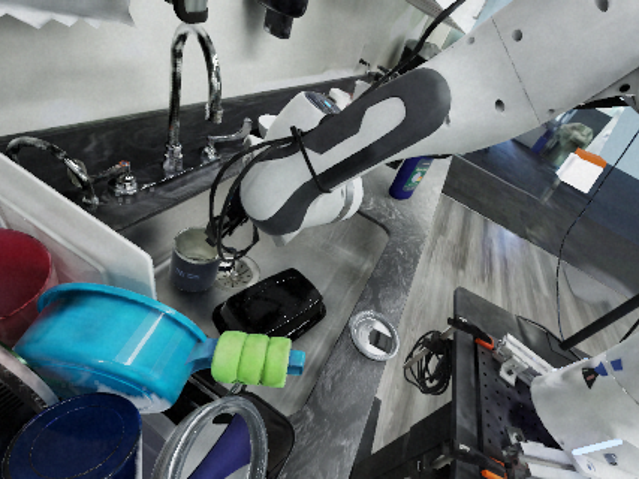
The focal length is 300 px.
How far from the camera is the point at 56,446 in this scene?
174 millimetres

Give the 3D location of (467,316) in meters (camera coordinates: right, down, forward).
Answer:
(0.362, 0.187, 0.705)

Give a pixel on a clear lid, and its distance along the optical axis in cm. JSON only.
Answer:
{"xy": [380, 339], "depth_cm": 49.3}

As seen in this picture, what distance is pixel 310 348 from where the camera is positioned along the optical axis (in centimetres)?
62.0

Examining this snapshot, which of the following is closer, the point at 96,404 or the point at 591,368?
the point at 96,404

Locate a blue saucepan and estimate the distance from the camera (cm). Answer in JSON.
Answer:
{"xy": [75, 333], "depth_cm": 18.7}

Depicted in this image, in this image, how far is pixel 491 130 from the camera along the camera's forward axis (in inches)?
10.38

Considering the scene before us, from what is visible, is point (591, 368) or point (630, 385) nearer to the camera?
point (630, 385)

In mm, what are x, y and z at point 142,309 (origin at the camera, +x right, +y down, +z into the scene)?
(-113, 45, 206)

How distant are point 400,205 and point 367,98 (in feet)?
2.097

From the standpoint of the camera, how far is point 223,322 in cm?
59.1

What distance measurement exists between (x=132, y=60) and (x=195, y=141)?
0.221 meters

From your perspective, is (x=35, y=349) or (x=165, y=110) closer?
(x=35, y=349)

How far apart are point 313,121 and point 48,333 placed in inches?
12.87

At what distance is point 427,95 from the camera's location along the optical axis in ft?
0.811

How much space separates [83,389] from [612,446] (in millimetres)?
664

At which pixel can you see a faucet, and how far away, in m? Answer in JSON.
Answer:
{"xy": [214, 72], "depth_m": 0.424}

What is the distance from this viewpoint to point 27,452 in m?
0.168

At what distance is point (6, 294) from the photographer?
0.964ft

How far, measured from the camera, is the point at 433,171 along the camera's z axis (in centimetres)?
118.3
